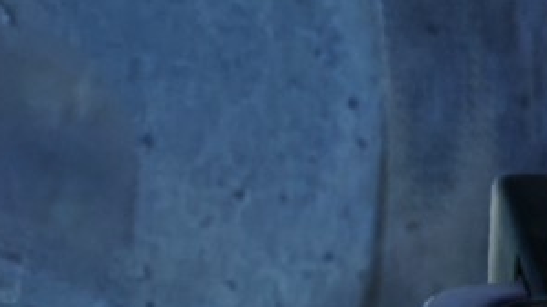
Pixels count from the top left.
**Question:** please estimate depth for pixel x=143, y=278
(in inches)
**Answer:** About 9.0 in from the camera.

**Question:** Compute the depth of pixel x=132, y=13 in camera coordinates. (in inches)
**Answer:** It's about 8.5 in away.

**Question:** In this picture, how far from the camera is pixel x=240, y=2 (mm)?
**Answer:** Depth: 208 mm.

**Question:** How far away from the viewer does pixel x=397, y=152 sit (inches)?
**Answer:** Pixel x=397, y=152 sits about 7.9 in away.

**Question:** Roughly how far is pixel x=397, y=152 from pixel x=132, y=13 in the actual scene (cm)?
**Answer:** Close to 4.9 cm.

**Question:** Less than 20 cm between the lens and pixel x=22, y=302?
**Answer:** Nope

